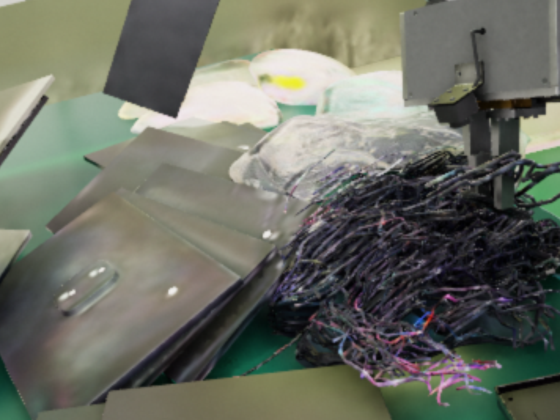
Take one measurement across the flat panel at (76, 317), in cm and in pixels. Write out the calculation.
Actual span ≈ 24.8 cm
Edges: (9, 374), (176, 234)
Span in pixels = √((176 − 9)² + (374 − 234)²) = 218 px
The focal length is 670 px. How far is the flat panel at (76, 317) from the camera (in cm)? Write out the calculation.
Distance = focal length × actual span ÷ span in pixels = 670 × 24.8 ÷ 218 = 76.2 cm
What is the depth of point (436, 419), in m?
0.563
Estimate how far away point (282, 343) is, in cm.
71.3
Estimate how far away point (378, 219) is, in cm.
69.4
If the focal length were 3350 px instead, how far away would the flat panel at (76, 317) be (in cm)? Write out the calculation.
Distance = focal length × actual span ÷ span in pixels = 3350 × 24.8 ÷ 218 = 381.1 cm
